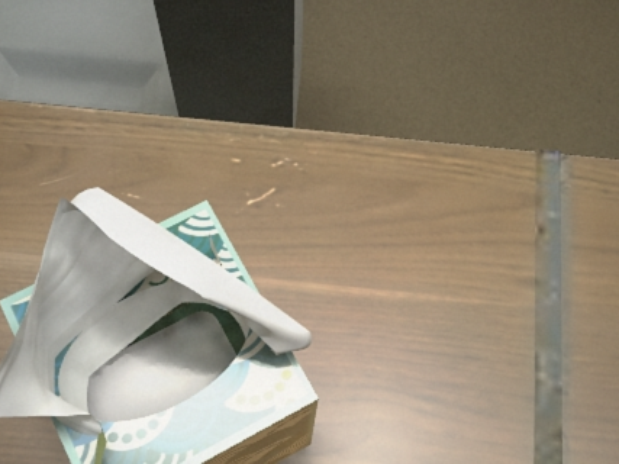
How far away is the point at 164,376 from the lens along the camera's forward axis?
17.16 inches

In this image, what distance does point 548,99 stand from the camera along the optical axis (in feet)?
5.375

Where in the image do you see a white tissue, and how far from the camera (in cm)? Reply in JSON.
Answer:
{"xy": [70, 293], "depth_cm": 39.1}

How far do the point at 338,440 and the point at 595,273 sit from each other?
19.5cm

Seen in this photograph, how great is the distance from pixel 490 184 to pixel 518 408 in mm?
147

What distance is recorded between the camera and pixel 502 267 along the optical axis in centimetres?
57.2

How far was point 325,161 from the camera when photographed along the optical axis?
597 millimetres

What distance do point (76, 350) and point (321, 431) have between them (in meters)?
0.173

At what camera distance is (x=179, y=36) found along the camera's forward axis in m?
0.937

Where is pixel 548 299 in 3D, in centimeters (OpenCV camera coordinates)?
(15.0, 4.2, 56.4)

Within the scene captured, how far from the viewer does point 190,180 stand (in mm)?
589

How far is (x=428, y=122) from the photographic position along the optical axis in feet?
5.294

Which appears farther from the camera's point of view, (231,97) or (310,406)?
(231,97)

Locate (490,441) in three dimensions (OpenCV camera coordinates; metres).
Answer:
(0.107, 0.123, 0.530)

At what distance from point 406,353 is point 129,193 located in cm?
20.6

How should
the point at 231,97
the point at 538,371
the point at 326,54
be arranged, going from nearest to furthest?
1. the point at 538,371
2. the point at 231,97
3. the point at 326,54

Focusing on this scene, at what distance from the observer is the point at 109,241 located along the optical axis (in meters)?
0.390

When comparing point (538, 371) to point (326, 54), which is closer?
point (538, 371)
